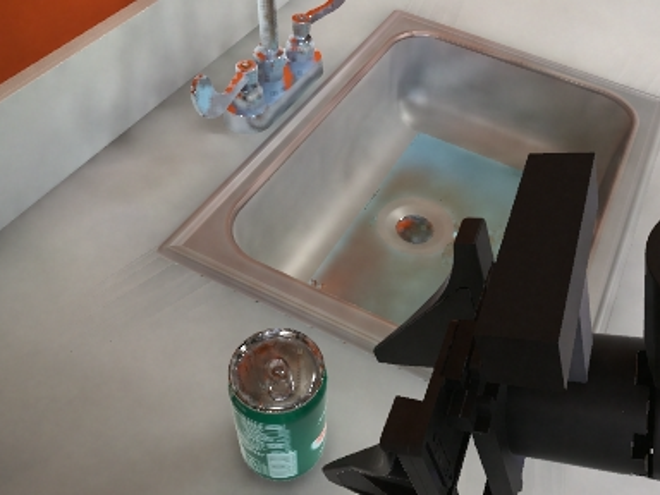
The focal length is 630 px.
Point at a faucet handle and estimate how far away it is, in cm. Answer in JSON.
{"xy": [208, 107], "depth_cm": 53.7}
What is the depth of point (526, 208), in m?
0.222
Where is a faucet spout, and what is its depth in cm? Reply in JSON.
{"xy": [268, 33], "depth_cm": 62.1}
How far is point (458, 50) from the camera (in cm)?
79.4
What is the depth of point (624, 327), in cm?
52.6
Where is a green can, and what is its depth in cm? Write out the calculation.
Position in the image: (286, 361)
Edges: (230, 404), (326, 404)
Size in pixels = 326 - 230 = 96 px
Physical size ≈ 5.4 cm
Distance = focal length × physical size / size in pixels = 630 × 5.4 / 96 = 35.4 cm
